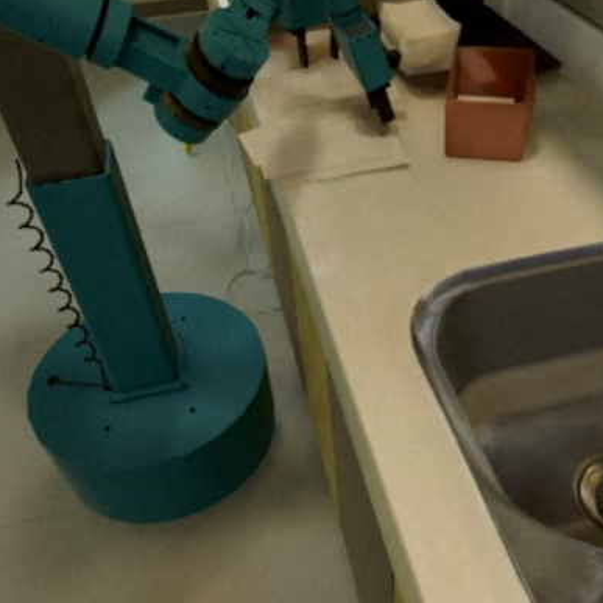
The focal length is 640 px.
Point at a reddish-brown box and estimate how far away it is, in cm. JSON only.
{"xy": [499, 69], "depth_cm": 108.9}
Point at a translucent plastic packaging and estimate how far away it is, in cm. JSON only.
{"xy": [426, 55], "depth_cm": 118.9}
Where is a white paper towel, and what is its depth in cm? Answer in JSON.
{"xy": [281, 119], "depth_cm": 110.9}
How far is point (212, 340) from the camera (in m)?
1.587
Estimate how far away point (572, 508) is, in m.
0.752
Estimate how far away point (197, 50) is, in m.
0.689
